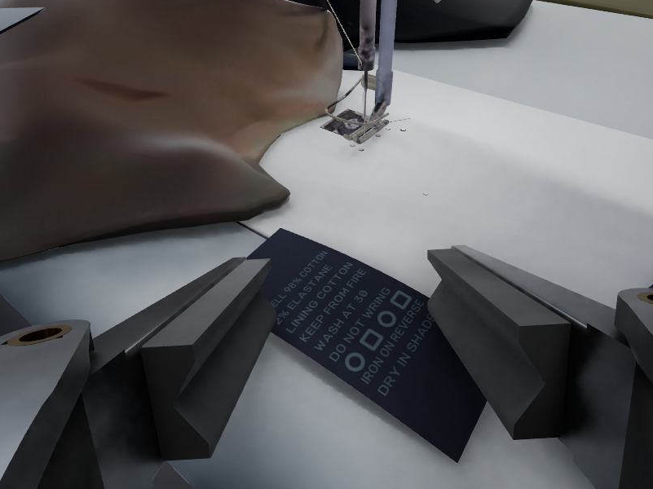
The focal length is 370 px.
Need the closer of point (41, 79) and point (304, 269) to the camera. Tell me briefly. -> Between point (41, 79) and point (304, 269), the one that comes first in depth is point (304, 269).
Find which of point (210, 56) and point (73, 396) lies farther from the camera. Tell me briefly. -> Of point (210, 56) and point (73, 396), the more distant from the viewpoint is point (210, 56).
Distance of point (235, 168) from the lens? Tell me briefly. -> In camera coordinates, point (235, 168) has a depth of 17.8 cm.
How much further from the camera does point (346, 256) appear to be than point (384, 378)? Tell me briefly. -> The difference in camera distance, point (346, 256) minus point (384, 378), is 3.3 cm.
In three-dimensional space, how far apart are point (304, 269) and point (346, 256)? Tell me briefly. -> Between point (304, 269) and point (346, 256), the distance is 1.6 cm.
